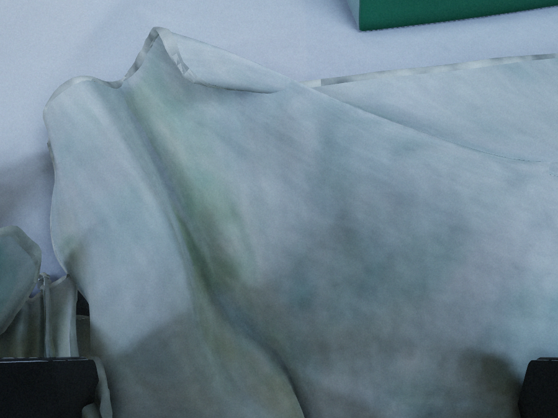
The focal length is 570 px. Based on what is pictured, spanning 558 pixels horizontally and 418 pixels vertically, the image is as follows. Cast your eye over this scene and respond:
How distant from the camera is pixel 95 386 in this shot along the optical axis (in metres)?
0.10

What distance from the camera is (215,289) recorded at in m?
0.13

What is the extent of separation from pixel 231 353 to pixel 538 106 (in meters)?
0.10

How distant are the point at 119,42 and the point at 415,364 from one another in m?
0.15

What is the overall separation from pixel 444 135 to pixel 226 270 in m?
0.06

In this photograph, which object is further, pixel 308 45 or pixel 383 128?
pixel 308 45

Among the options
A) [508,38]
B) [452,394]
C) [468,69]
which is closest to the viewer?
[452,394]

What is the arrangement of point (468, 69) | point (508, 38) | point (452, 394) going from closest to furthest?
1. point (452, 394)
2. point (468, 69)
3. point (508, 38)

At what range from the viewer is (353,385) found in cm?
11.2

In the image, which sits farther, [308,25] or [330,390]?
[308,25]

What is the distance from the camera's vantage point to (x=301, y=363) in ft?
0.39

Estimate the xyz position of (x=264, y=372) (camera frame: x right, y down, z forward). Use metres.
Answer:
(-0.003, 0.032, 0.110)

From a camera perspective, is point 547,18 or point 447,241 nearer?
point 447,241

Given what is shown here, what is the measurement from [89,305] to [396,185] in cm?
6.8

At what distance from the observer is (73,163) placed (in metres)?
0.14

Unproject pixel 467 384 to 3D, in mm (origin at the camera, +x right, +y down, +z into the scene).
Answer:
(34, 32, 104)

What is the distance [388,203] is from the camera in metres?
0.12

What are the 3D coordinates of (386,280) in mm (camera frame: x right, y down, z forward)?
(22, 15, 118)

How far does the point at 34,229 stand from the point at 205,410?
0.262 feet

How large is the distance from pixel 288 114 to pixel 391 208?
0.102 feet

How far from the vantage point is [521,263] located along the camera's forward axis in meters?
0.11

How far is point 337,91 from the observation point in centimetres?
13.6

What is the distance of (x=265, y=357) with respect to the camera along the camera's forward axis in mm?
118
